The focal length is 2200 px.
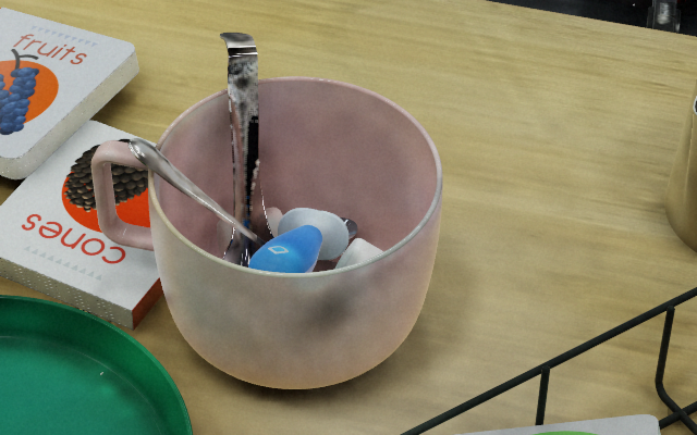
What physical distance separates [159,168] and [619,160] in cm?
25.8

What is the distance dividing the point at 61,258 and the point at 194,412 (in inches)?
4.09

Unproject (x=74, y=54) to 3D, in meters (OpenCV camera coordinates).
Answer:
(-0.136, -0.081, 1.093)

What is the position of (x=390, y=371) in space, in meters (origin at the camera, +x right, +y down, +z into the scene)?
(0.019, 0.068, 0.976)

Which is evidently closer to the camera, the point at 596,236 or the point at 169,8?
the point at 596,236

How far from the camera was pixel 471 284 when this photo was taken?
1.015 metres

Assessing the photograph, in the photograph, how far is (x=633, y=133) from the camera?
1.091m

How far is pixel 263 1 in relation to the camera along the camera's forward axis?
45.73 inches

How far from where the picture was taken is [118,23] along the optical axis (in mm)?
1147

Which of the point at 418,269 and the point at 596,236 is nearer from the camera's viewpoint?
the point at 418,269

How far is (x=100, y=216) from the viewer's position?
0.980m

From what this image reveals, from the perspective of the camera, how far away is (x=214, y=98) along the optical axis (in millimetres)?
971

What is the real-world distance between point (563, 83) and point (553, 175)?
2.74 inches

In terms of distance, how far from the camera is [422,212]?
0.981m

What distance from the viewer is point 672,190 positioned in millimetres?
1035

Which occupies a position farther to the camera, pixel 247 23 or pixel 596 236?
pixel 247 23

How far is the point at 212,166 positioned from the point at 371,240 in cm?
8.3

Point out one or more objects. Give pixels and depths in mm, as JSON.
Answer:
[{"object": "blue handled utensil", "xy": [307, 238], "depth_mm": 939}, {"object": "metal utensil", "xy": [246, 177], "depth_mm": 979}, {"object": "black wire basket", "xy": [677, 417], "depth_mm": 953}, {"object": "steel spoon", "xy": [188, 189], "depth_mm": 941}]
